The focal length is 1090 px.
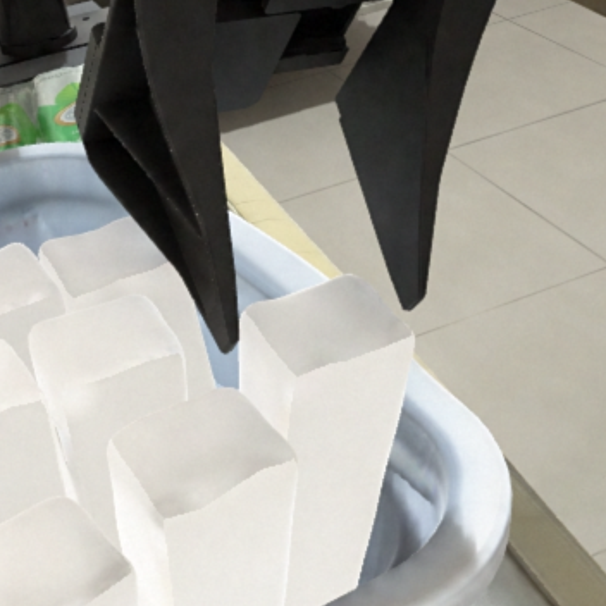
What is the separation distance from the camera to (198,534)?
269mm

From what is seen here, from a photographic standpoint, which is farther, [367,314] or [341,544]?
[341,544]

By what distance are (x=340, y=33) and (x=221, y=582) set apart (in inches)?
7.01

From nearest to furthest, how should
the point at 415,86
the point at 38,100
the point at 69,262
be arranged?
1. the point at 415,86
2. the point at 69,262
3. the point at 38,100

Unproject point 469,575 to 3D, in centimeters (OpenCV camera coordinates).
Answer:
(4.4, 7.3, 29.7)

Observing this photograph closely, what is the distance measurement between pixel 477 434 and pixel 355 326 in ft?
0.196

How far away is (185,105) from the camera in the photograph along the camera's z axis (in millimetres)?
279

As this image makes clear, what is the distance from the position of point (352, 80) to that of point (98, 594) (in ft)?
0.609

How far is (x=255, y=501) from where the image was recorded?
27.5cm

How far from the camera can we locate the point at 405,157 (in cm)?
32.6

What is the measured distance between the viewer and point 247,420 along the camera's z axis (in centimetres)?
28.4

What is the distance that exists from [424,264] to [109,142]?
0.102 m

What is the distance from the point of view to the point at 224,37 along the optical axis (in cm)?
31.1

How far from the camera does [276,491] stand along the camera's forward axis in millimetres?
277

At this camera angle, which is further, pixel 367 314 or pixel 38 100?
pixel 38 100

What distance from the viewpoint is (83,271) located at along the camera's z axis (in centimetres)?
34.7

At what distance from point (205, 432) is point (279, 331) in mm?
42

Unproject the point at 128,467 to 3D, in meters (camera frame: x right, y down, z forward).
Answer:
(-0.045, 0.042, 0.278)

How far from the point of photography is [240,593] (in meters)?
0.298

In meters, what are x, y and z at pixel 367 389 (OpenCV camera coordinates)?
(0.018, 0.025, 0.311)

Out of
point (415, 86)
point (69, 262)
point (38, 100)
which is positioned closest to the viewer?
point (415, 86)

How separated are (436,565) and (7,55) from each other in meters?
0.690
